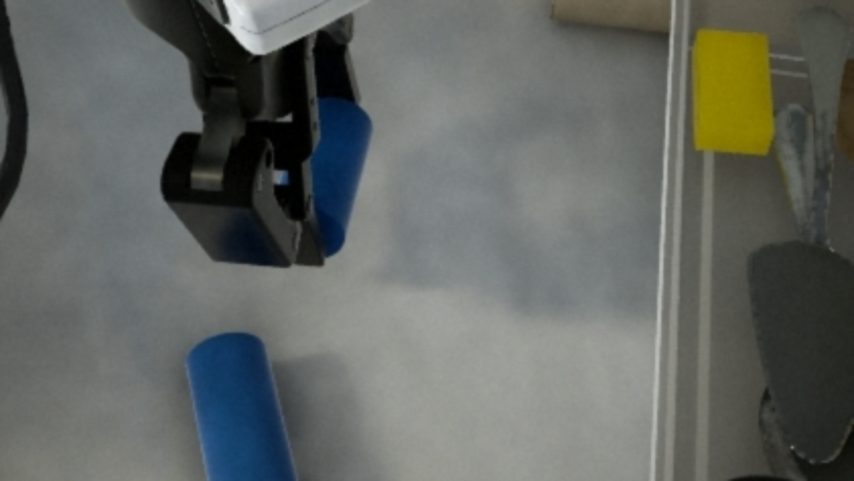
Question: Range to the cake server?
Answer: Close to 0.465 m.

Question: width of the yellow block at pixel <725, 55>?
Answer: I'd put it at 0.030 m.

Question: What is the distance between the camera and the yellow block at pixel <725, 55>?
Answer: Roughly 0.536 m from the viewpoint.

